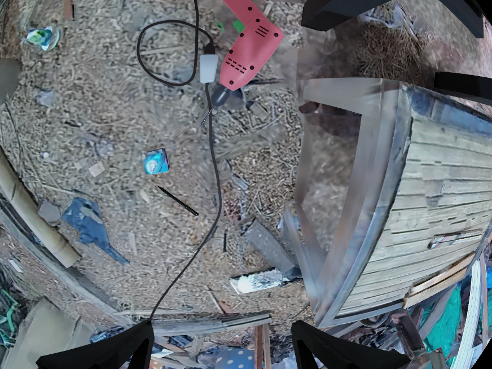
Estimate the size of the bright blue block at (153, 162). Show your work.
Physical size ≈ 6.4 cm
Opposite edges: (143, 165), (168, 159)
Apparent size = √((168 - 143)² + (165 - 159)²) = 26 px
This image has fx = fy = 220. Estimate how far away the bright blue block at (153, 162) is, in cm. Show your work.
Depth = focal length · physical size / apparent size = 220 · 6.4 / 26 = 54.2 cm
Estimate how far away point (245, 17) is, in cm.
33.1
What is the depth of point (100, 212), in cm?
60.2
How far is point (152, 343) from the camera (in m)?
0.104
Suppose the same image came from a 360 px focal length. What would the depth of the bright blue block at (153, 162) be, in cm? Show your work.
Depth = focal length · physical size / apparent size = 360 · 6.4 / 26 = 88.6 cm
